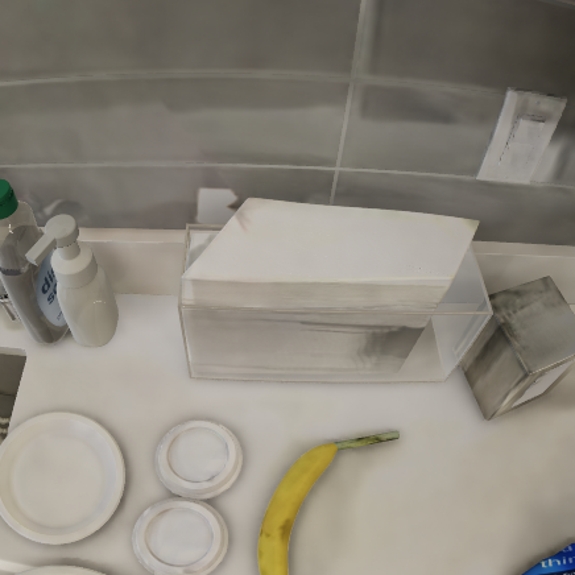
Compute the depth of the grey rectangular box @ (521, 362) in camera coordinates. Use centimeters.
49.8 cm
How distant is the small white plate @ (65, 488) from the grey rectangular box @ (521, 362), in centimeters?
49.0 cm
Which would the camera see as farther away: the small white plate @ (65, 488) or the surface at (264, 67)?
the small white plate @ (65, 488)
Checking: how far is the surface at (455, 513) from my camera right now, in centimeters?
50.7 cm
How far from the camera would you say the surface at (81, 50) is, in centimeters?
38.5 cm
